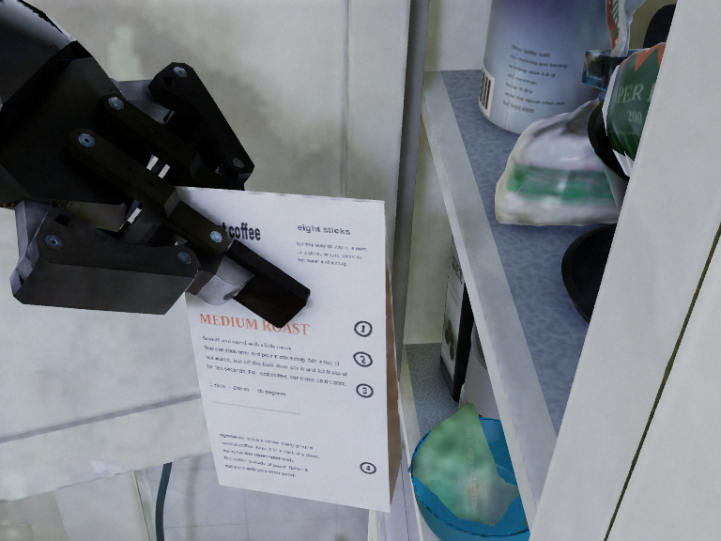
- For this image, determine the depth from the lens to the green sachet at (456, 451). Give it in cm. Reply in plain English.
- I'd say 72 cm.
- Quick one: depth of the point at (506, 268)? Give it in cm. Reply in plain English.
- Somewhere near 50 cm.
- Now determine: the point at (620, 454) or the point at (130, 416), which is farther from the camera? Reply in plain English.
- Farther: the point at (130, 416)
